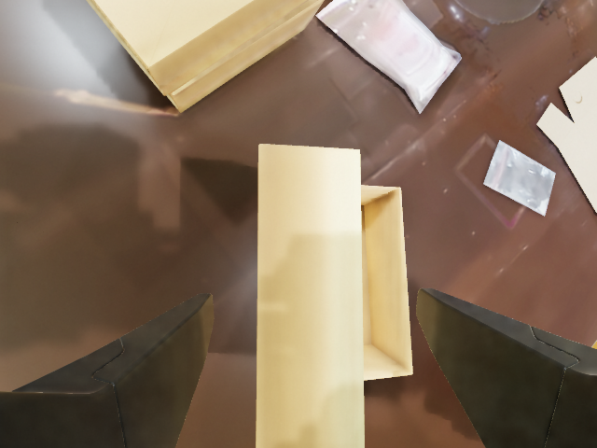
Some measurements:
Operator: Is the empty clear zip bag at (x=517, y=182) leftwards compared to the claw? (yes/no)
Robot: No.
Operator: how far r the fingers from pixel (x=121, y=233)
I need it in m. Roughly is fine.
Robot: About 0.17 metres.
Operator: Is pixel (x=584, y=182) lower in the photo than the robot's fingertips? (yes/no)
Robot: No.
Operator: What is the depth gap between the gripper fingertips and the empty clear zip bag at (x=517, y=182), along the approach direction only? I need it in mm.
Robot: Around 201 millimetres forward.
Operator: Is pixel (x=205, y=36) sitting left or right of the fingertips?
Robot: Looks like left.
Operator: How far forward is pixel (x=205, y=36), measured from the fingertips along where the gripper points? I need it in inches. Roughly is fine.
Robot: It's 3 inches.
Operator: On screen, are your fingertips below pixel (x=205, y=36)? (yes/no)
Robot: Yes.
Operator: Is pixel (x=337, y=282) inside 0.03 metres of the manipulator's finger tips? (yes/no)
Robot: Yes.
